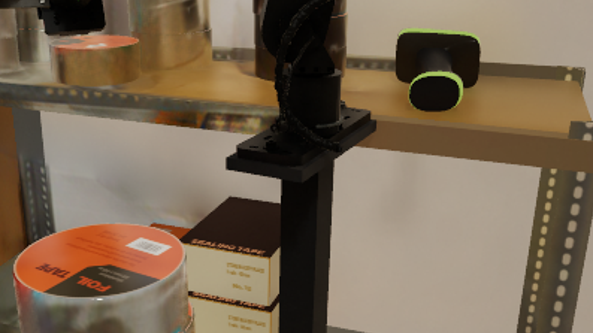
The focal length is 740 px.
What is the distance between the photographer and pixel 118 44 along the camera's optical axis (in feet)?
3.36

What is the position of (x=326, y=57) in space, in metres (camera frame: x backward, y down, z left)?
(-0.711, -0.103, -0.028)

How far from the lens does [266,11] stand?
70.1 centimetres

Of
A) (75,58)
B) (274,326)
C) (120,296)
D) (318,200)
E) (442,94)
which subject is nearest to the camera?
(120,296)

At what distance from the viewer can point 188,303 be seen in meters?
0.57

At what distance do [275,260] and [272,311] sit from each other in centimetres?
7.5

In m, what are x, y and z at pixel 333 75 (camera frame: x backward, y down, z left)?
(-0.739, -0.090, -0.036)

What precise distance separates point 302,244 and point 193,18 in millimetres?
470

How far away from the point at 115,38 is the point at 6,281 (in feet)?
1.73

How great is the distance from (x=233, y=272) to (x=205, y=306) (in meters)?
0.07

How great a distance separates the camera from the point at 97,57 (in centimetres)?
98.9

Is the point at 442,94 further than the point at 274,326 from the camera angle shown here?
No

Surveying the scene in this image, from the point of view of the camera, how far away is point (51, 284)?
1.603 feet

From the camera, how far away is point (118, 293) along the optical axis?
1.575ft

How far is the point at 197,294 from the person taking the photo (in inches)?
43.97

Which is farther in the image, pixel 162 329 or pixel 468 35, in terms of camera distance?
pixel 468 35

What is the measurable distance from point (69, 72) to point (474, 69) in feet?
1.78

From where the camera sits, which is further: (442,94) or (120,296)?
(442,94)

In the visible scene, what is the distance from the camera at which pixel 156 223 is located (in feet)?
4.47

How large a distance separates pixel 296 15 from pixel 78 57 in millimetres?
435

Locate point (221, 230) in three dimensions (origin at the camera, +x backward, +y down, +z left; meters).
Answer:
(-1.156, 0.102, 0.118)

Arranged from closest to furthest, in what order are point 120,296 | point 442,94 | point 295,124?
point 120,296 → point 295,124 → point 442,94

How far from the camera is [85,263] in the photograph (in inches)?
20.49
